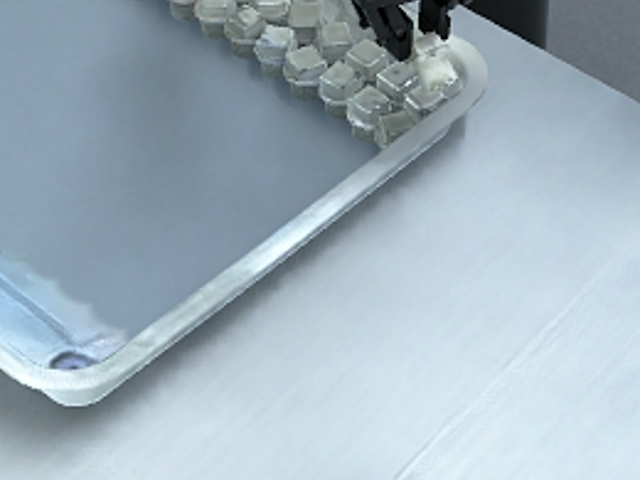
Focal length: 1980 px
> I'm checking: the plastic plug @ (x=429, y=70) further than 2m from the camera?
No.
> What depth would a depth sensor at the camera report for pixel (x=237, y=45) in metres? Answer in a sentence.
The distance between the camera and pixel (x=237, y=45) comes out to 1.201m.
> Which is the more distant of pixel (x=400, y=28) and pixel (x=257, y=40)? Answer in a sentence.
Checking pixel (x=400, y=28) against pixel (x=257, y=40), the farther from the camera turns out to be pixel (x=257, y=40).
> Please tell me the depth of pixel (x=168, y=291) as seen from the camera. Measure in metres. Answer in a sentence.
Seen from the camera, pixel (x=168, y=291) lies at a depth of 1.081m.
> How far would I have to move to get from the plastic plug @ (x=429, y=70) to pixel (x=146, y=321) in a straight line in metres? Answer in a sentence.
The Euclidean distance from the plastic plug @ (x=429, y=70) to pixel (x=146, y=321) measures 0.201m.
> I'd like the distance from the camera to pixel (x=146, y=321). Measure in metres. Answer in a sentence.
The camera is separated from pixel (x=146, y=321) by 1.067m.
> Pixel (x=94, y=151) is less than 2m from camera, true?
Yes.
> Please tell me the depth of pixel (x=38, y=304) as seen from the camera. Measure in metres. Answer in a sentence.
Seen from the camera, pixel (x=38, y=304) lies at a depth of 1.077m.
